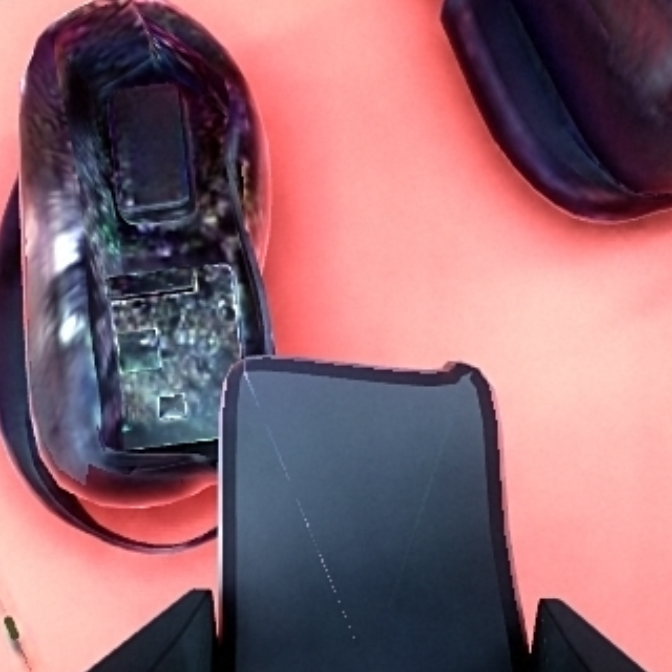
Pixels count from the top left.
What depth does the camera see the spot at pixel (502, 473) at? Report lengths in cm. about 11.5 cm
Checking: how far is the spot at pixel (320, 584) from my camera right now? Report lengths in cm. about 10.5 cm
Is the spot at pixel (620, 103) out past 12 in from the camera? no
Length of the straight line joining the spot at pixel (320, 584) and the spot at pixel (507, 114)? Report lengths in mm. about 136 mm
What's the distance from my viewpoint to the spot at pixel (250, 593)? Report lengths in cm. about 10.5 cm
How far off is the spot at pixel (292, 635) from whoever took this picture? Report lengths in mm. about 103 mm
